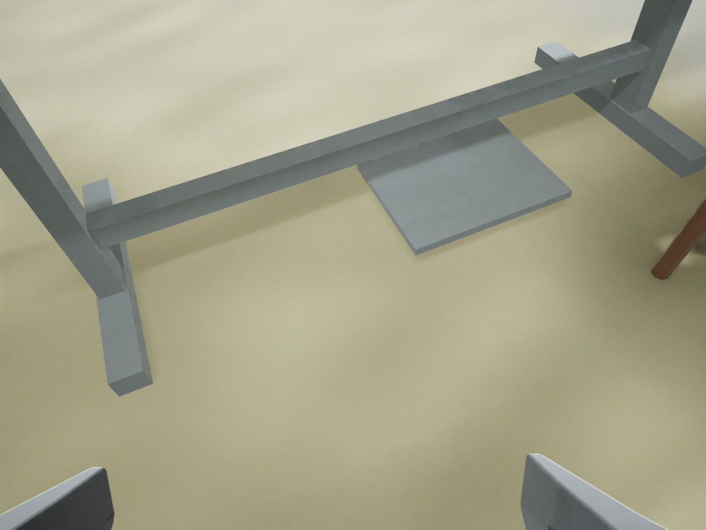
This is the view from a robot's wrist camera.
Pick the nearer of the surface at (536,454) and the surface at (668,270).
a) the surface at (536,454) b) the surface at (668,270)
a
Less than 0.2 metres from the camera: is that where the surface at (76,498) is?
a) No b) Yes
b
What distance separates the surface at (52,499) from the camera?
a) 0.049 metres b) 0.094 metres c) 0.026 metres
b
From the camera's point of view, which is nearer: the surface at (582,501) or the surface at (534,475)?
a) the surface at (582,501) b) the surface at (534,475)
a
